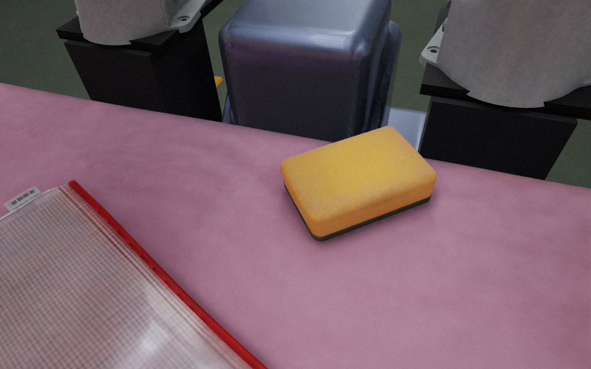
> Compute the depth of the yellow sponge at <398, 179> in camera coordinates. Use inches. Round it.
12 in.
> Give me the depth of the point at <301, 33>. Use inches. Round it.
19 in.
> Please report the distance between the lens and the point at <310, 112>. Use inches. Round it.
22 in.
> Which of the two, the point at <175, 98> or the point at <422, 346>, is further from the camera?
The point at <175, 98>.
